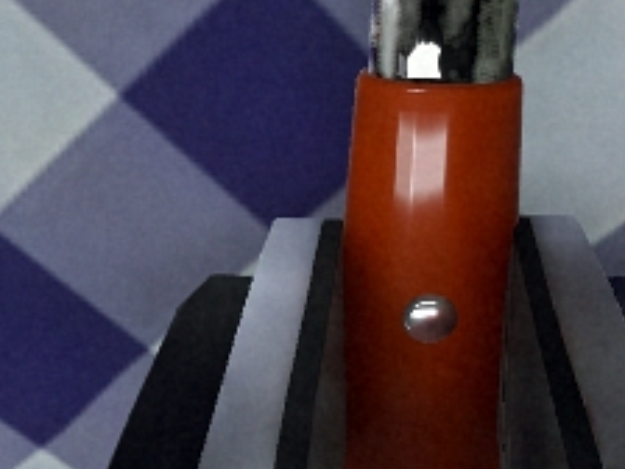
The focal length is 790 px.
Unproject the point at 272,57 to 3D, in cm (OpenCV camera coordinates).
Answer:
(-0.7, -3.3, 14.6)

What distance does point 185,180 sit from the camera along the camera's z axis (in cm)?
15.9

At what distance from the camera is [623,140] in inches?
5.77

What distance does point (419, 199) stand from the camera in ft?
0.216

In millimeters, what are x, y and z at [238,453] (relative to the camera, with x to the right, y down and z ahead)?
(-4, 13, 47)

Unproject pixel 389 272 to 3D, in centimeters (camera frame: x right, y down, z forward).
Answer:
(0.7, 0.3, 6.9)

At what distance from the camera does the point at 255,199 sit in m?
0.160

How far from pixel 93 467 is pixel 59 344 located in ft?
0.116

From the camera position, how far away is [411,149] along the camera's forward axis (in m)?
0.064

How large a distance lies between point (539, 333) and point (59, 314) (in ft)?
0.460

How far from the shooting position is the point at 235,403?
0.051m

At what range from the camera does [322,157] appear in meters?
0.154

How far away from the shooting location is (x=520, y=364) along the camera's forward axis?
0.197ft

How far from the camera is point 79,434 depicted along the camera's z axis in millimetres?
193
